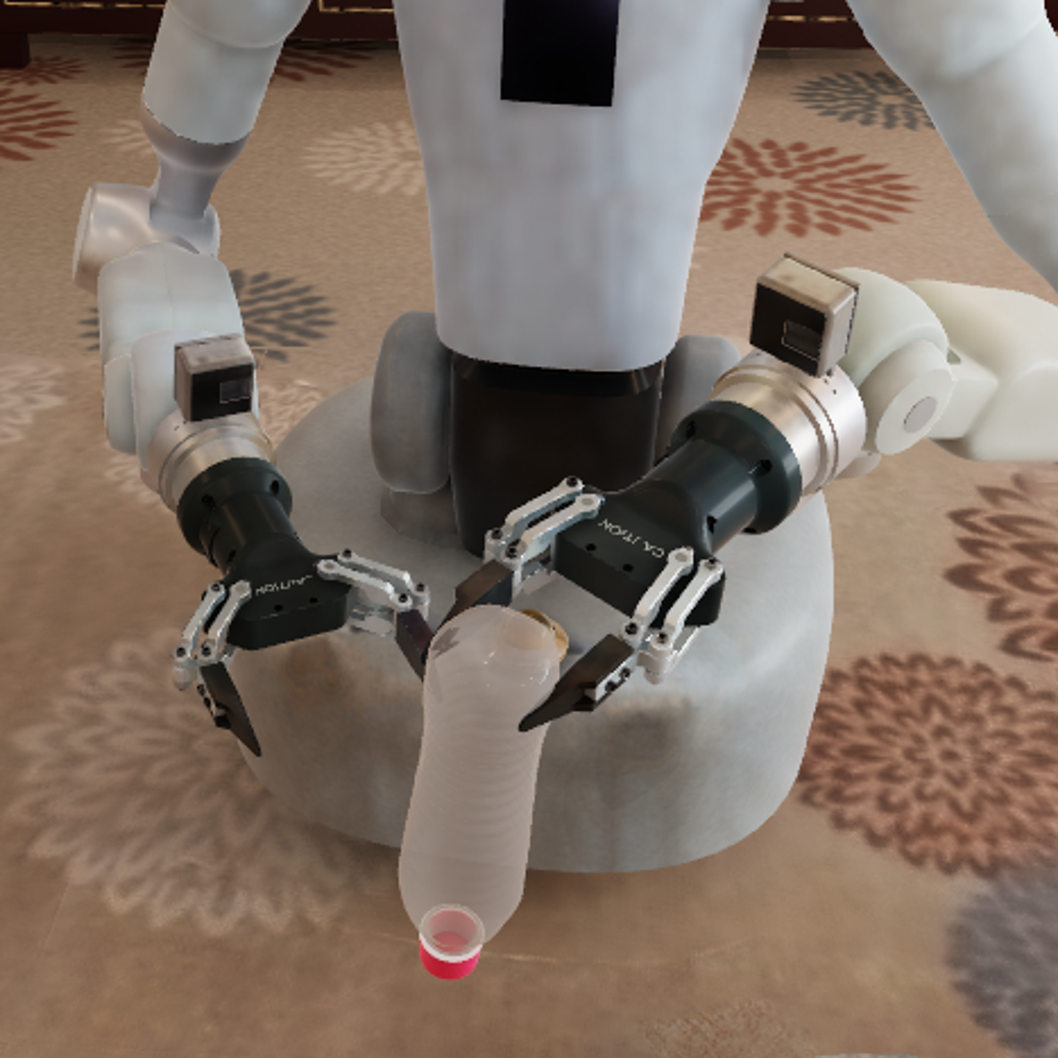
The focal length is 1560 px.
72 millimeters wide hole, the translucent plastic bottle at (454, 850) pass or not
yes
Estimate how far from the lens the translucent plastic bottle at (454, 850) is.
697 millimeters
